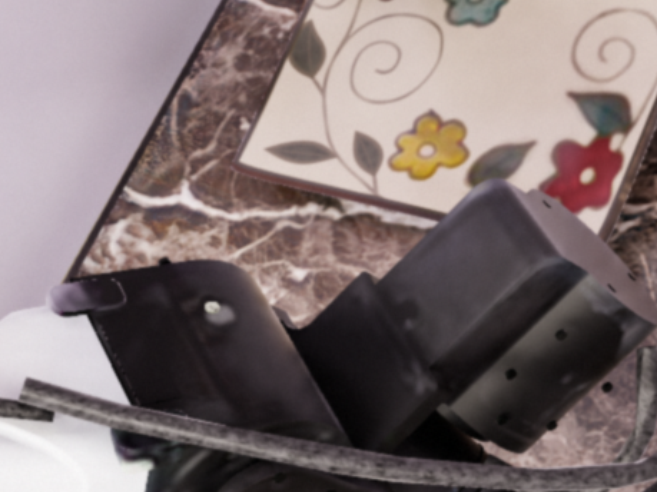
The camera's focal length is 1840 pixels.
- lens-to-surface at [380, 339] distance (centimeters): 53.7
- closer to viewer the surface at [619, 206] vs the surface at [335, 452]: surface at [335, 452]
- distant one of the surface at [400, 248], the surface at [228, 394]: surface at [400, 248]
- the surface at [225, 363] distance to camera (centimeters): 49.8
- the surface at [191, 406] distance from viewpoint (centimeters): 48.3
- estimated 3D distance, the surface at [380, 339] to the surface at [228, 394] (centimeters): 6.4
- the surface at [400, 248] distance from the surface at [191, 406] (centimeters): 34.8
